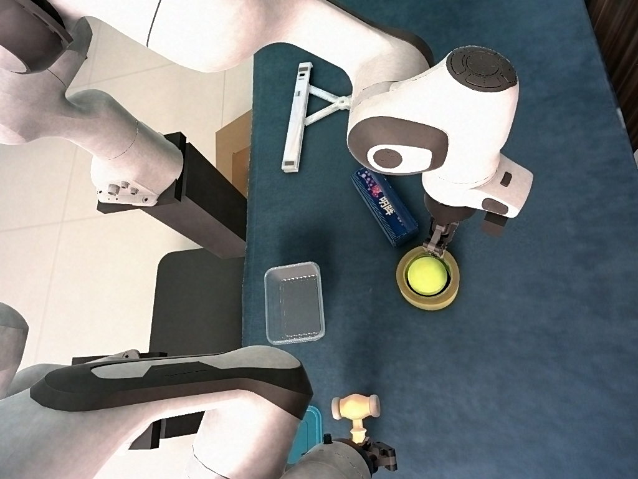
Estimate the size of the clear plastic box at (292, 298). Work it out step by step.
Physical size ~ 14.0 cm
Opposite edges: (290, 265), (296, 342)
Apparent size = sqrt((296 - 290)**2 + (342 - 265)**2) = 77 px
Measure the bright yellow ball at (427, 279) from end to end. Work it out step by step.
Physical size ~ 6.4 cm
Opposite edges: (427, 256), (427, 295)
Apparent size = 295 - 256 = 39 px
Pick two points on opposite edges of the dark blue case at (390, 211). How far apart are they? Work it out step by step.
Physical size ~ 16.8 cm
Opposite edges: (362, 167), (408, 240)
Apparent size = sqrt((408 - 362)**2 + (240 - 167)**2) = 86 px
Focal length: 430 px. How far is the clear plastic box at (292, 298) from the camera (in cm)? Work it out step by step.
Depth = focal length * physical size / apparent size = 430 * 14.0 / 77 = 78.2 cm
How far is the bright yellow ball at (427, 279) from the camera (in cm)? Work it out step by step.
Depth = focal length * physical size / apparent size = 430 * 6.4 / 39 = 70.6 cm
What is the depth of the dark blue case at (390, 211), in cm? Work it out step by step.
Depth = focal length * physical size / apparent size = 430 * 16.8 / 86 = 84.0 cm
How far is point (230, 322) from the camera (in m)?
1.456
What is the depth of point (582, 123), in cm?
78.1
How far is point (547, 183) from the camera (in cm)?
76.2
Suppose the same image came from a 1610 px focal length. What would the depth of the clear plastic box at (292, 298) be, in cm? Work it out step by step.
Depth = focal length * physical size / apparent size = 1610 * 14.0 / 77 = 292.7 cm
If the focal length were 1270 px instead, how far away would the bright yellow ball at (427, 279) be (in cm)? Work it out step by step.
Depth = focal length * physical size / apparent size = 1270 * 6.4 / 39 = 208.4 cm
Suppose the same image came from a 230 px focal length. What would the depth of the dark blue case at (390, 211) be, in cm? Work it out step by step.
Depth = focal length * physical size / apparent size = 230 * 16.8 / 86 = 44.9 cm
